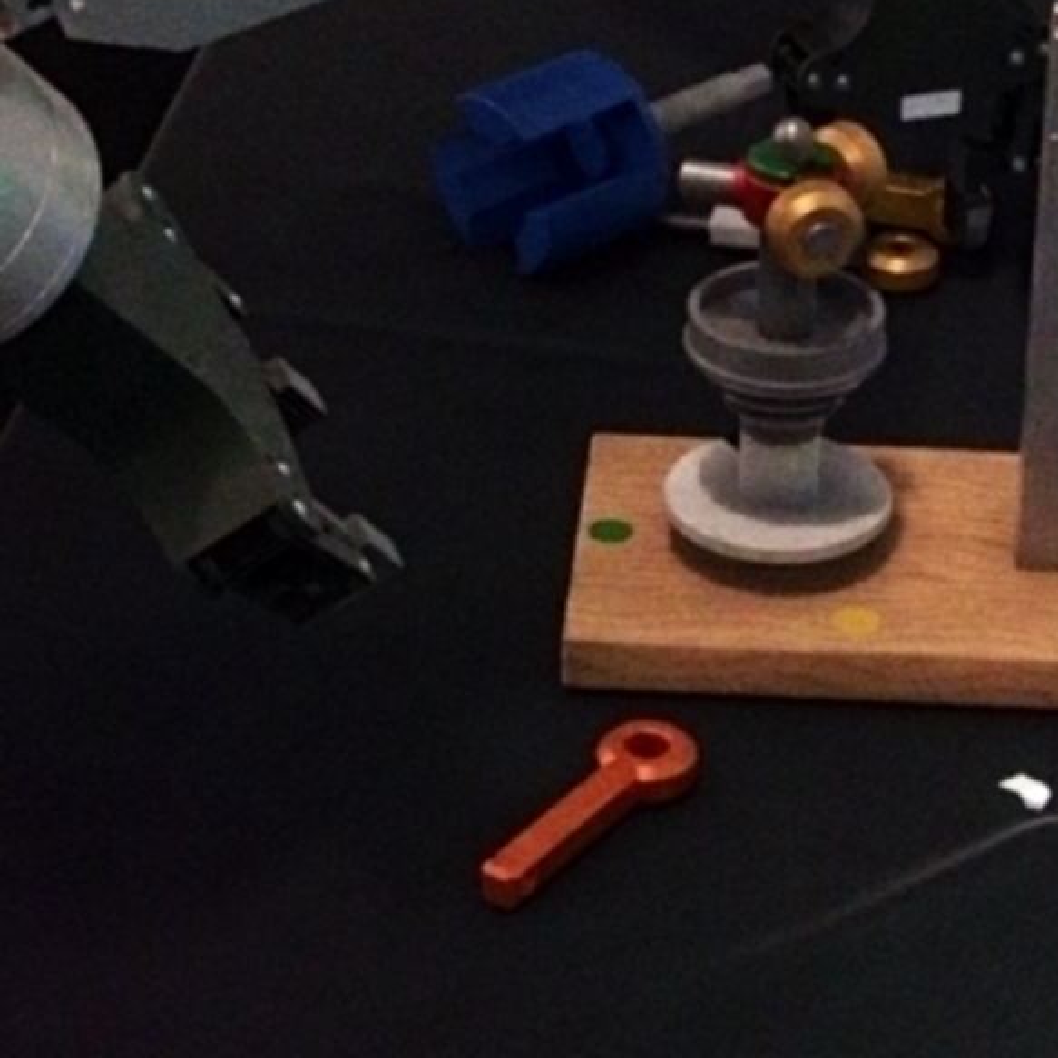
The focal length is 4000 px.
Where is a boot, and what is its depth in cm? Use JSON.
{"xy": [797, 378], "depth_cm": 107.8}
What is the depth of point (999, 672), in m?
1.088
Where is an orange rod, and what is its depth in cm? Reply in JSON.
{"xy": [637, 768], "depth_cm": 104.2}
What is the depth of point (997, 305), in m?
1.303
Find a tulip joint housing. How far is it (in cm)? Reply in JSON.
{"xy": [579, 176], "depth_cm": 133.5}
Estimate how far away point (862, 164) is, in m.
1.083
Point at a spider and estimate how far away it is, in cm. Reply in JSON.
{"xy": [754, 193], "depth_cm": 107.1}
